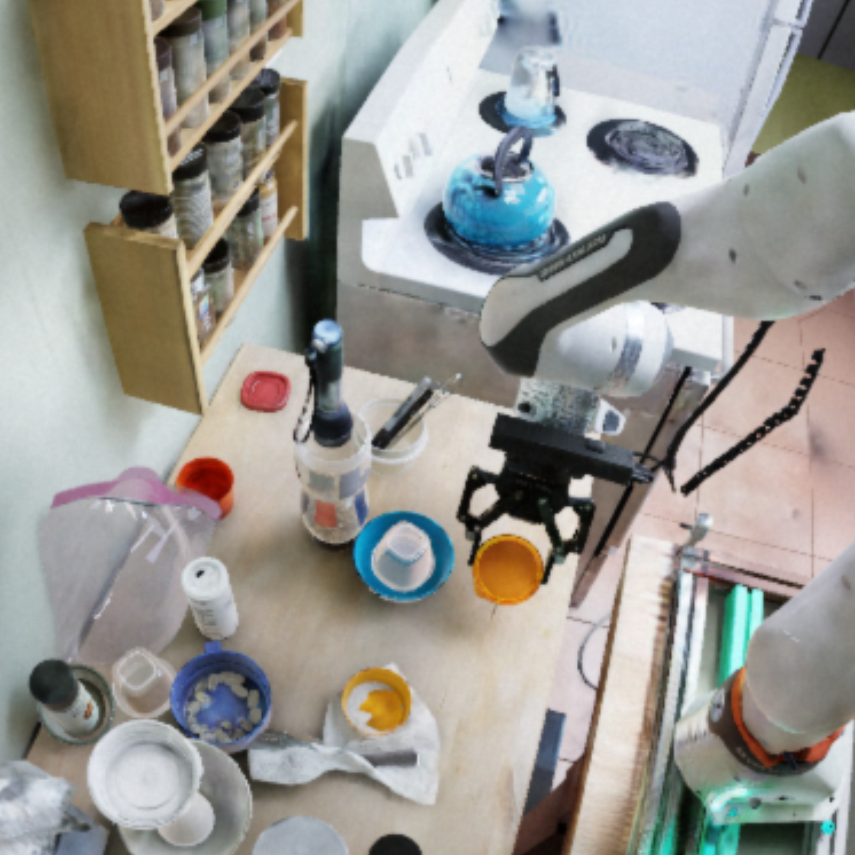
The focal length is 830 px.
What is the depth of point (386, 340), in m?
1.420
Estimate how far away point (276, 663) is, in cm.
89.7
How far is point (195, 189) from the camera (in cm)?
75.6
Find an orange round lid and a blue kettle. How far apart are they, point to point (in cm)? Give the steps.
Orange round lid: at (505, 567), depth: about 89.8 cm
Blue kettle: at (475, 200), depth: about 128.0 cm
Difference in the image plane: about 51.3 cm
Depth difference = 128.0 - 89.8 = 38.2 cm
Straight-line distance = sqrt(difference in the image plane^2 + depth difference^2) = sqrt(51.3^2 + 38.2^2) = 64.0 cm
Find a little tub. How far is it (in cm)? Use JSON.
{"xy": [138, 668], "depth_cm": 81.6}
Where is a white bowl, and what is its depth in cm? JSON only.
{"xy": [228, 775], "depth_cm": 78.7}
